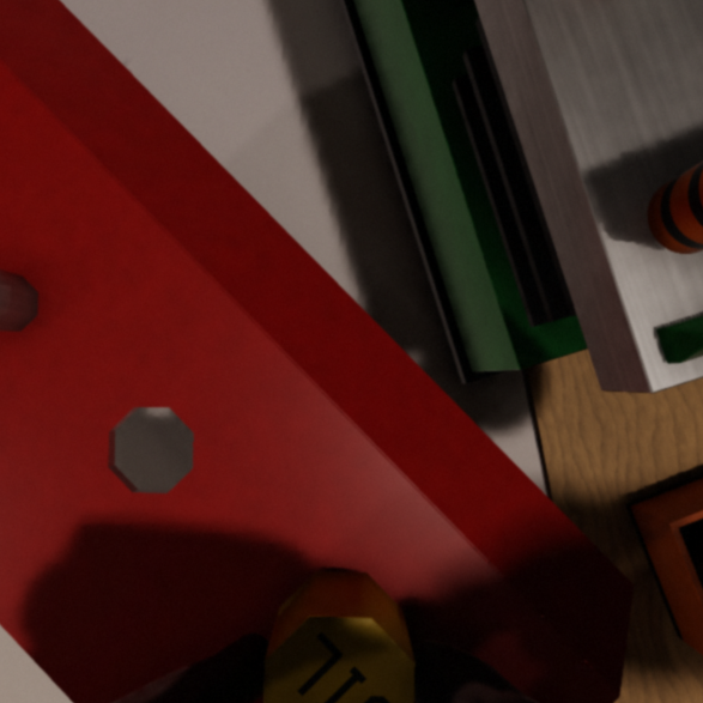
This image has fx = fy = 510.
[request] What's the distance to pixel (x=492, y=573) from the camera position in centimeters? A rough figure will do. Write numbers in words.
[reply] eleven centimetres
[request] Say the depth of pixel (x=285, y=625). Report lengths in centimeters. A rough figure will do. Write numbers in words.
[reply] nine centimetres
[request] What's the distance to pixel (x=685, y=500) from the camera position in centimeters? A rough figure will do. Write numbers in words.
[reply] twenty-one centimetres
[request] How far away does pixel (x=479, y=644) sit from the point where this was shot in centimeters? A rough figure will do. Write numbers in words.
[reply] eleven centimetres
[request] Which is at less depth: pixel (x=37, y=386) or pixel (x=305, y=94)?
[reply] pixel (x=37, y=386)
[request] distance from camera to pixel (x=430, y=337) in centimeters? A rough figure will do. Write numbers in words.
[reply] twenty-three centimetres
